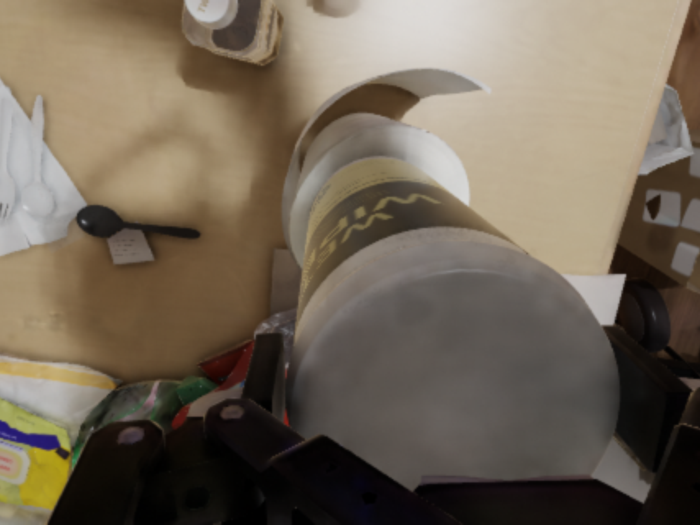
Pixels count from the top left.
What depth would a depth sensor at the camera report for the white paper towel roll at (433, 151) (centimeters)? Just the number.
32.7
Tell me the distance from the viewpoint to the clear bottle at (253, 23). I need it in centimeters. Just the number.
40.1
Which has the larger depth value, the white plastic fork at (0, 191) or point (653, 305)?
point (653, 305)
Point (466, 407) or point (346, 95), which one's closer?
point (466, 407)
What's the depth of the white plastic spoon at (35, 197) in this frame (centimeters)? Just the number.
59.7
What is the depth value of point (43, 33) (centimeters)? Just the number.
55.1
Point (454, 271) — depth (centimeters)? Just the number.
12.2
